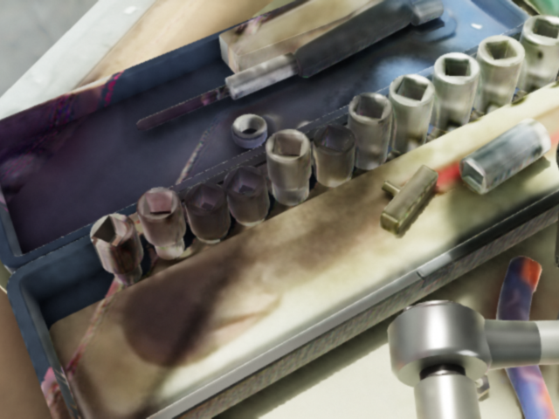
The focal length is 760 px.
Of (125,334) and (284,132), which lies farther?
(284,132)

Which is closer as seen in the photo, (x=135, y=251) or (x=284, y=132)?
(x=135, y=251)

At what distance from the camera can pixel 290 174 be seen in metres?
0.373

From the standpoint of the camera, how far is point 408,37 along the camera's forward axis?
0.472 m

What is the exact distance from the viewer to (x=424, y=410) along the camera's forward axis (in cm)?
25.0

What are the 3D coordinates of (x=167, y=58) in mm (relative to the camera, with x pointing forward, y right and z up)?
(448, -66, 88)

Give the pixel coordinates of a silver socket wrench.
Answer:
[476,339]

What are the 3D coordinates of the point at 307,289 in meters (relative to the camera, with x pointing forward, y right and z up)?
(0.353, 0.013, -0.037)

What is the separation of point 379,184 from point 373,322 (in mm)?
75

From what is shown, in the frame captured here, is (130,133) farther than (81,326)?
Yes

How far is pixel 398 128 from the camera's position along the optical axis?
0.401 meters

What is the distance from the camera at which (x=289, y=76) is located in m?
0.445

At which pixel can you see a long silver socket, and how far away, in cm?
(509, 151), 37.2 cm

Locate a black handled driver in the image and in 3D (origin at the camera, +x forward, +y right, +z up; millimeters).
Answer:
[369, 27], at (451, 53, 108)

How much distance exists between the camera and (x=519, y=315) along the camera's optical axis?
0.344 m

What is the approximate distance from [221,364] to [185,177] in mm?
119

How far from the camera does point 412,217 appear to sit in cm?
37.5

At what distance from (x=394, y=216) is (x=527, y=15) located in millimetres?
183

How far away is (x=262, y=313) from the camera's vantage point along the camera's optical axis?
347mm

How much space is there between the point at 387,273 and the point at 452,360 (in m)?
0.105
